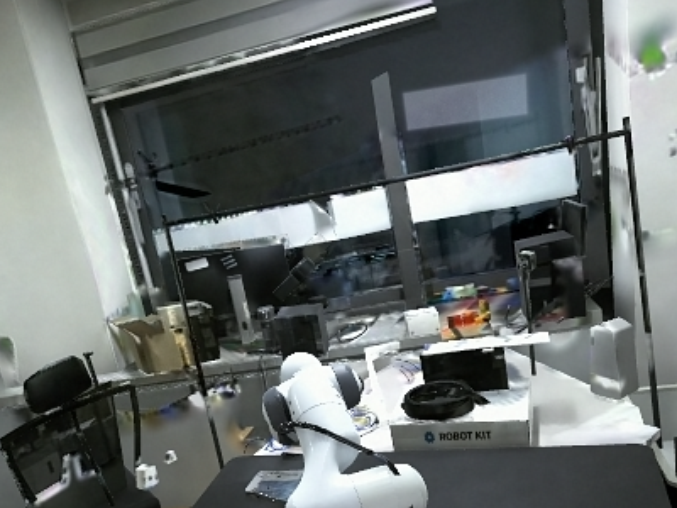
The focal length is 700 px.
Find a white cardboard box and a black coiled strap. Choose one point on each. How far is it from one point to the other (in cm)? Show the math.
White cardboard box: at (505, 412), depth ≈ 212.6 cm
Black coiled strap: at (435, 397), depth ≈ 230.2 cm
Difference across the image ≈ 17.0 cm
Depth difference = 230.2 − 212.6 = 17.6 cm
Distance = √(difference across the image² + depth difference²) = √(17.0² + 17.6²) = 24.5 cm
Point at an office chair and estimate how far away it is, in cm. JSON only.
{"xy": [77, 446], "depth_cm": 278.5}
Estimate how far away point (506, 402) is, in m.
2.190
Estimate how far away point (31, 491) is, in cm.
258.8
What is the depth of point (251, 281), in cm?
356.6
